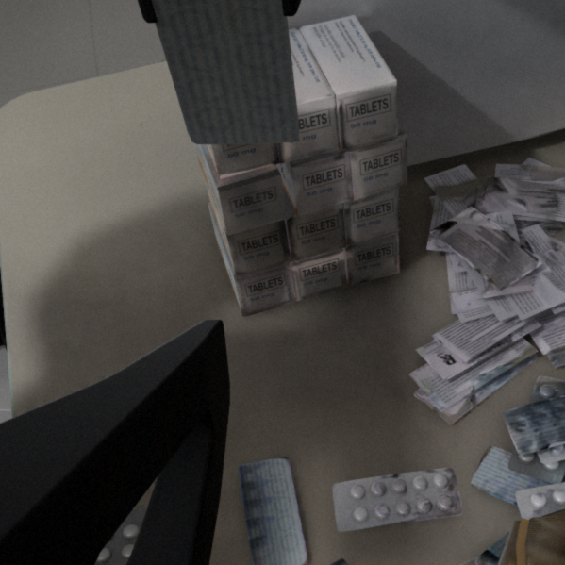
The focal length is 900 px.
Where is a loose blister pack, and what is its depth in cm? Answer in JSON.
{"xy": [389, 502], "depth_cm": 56.4}
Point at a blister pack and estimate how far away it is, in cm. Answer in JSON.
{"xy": [269, 515], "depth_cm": 55.9}
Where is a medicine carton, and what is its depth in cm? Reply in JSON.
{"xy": [263, 204], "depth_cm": 59.3}
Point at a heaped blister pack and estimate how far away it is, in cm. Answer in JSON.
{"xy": [521, 421], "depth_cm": 58.1}
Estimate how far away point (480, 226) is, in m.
0.679
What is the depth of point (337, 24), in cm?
61.3
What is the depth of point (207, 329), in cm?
12.3
